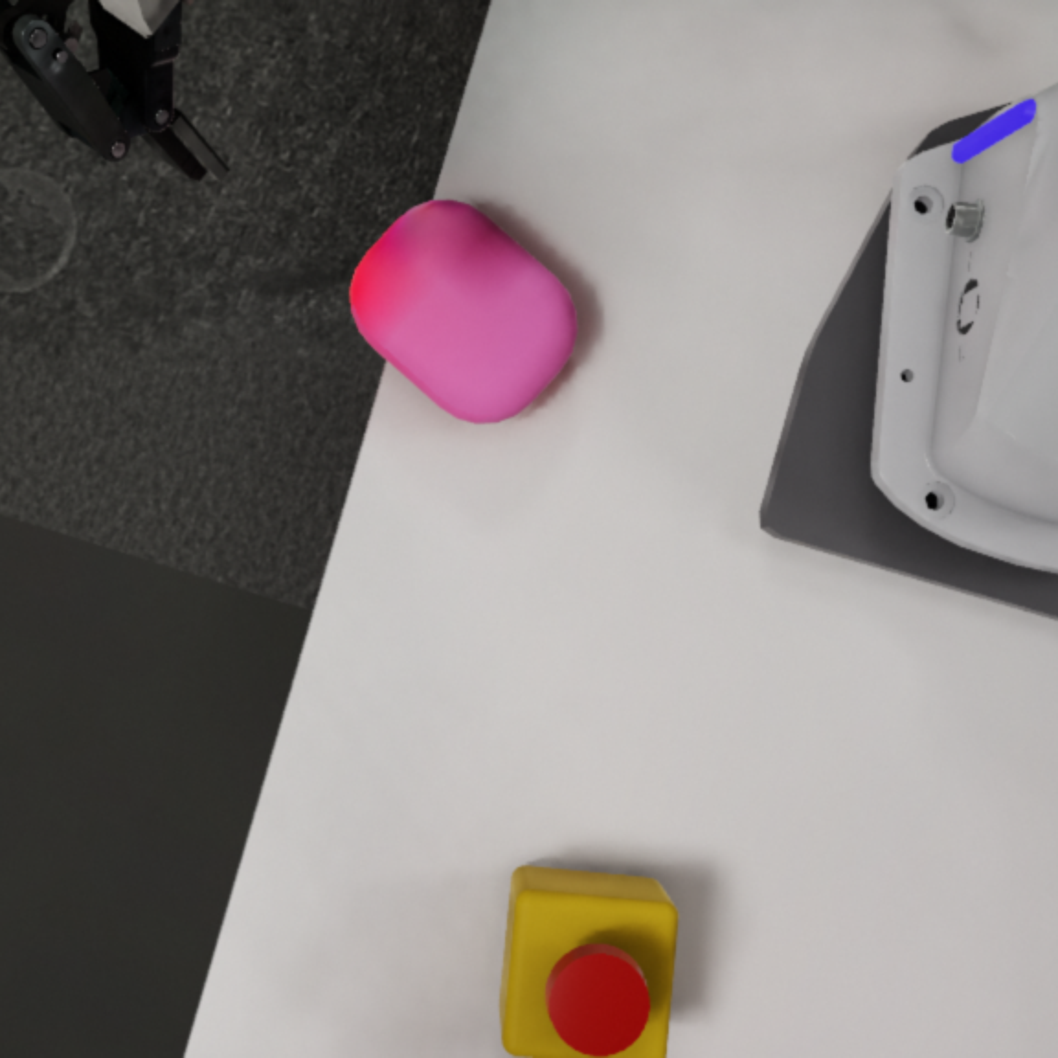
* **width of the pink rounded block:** 10.1cm
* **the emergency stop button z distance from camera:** 48.0cm
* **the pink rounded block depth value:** 54.1cm
